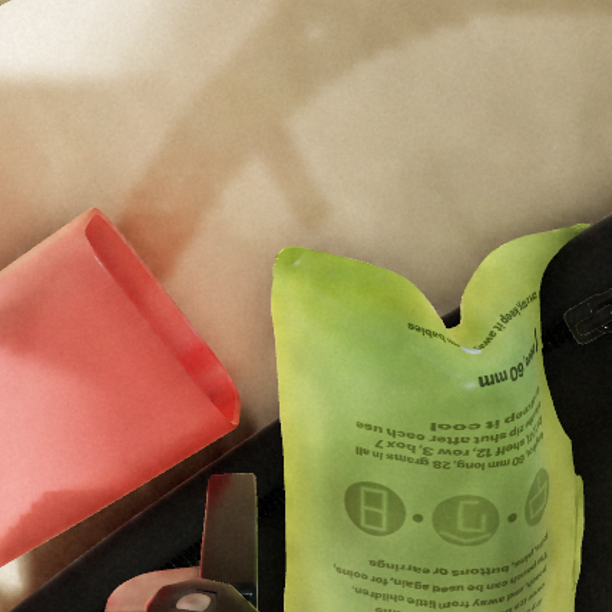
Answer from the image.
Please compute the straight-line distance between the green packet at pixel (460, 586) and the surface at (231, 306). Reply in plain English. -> It's about 0.062 metres.
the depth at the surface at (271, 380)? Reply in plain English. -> About 0.187 metres.
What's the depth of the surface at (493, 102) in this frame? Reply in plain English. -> Depth: 0.170 metres.
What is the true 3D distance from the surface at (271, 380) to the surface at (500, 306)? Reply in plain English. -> About 0.050 metres, straight-line.
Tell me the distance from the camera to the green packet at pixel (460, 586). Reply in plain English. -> The camera is 0.164 metres from the green packet at pixel (460, 586).
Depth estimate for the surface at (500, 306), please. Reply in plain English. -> Roughly 0.156 metres.
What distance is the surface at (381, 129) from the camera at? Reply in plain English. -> It's 0.171 metres away.
